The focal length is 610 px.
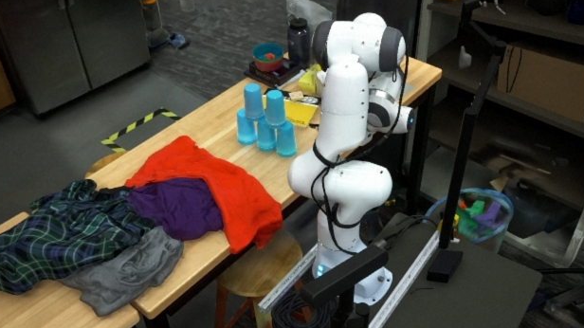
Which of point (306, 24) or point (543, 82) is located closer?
point (306, 24)

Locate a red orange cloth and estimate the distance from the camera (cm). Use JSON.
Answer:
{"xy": [242, 217], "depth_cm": 186.4}

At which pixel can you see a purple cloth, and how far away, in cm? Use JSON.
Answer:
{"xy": [189, 213], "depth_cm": 181.9}

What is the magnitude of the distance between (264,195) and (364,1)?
4.440ft

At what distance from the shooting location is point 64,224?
5.775 feet

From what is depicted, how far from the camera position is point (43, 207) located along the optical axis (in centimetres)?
180.7

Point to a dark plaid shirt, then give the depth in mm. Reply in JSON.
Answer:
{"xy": [106, 229], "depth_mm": 1680}

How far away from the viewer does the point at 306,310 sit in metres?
2.45

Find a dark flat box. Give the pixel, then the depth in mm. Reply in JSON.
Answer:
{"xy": [278, 79], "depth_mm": 2385}

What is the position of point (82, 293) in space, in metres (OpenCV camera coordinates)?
(-0.583, 0.361, 1.688)

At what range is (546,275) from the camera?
9.725 ft

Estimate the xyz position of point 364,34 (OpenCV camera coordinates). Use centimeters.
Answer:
(16.2, -29.0, 135.8)

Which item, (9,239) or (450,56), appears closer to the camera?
(9,239)

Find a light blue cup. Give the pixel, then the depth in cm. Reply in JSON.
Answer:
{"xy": [276, 103], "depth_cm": 198.2}

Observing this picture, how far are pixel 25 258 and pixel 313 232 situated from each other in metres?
1.78

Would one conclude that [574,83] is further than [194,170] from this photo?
Yes

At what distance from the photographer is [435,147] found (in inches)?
145.15

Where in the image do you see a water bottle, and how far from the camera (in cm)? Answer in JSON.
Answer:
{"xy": [298, 52], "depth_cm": 245.3}

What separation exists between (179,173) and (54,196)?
0.39 metres

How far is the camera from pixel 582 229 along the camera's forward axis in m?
2.77

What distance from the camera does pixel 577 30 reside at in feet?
7.79

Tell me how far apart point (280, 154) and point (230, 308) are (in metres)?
1.06

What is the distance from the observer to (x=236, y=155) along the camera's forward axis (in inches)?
83.68
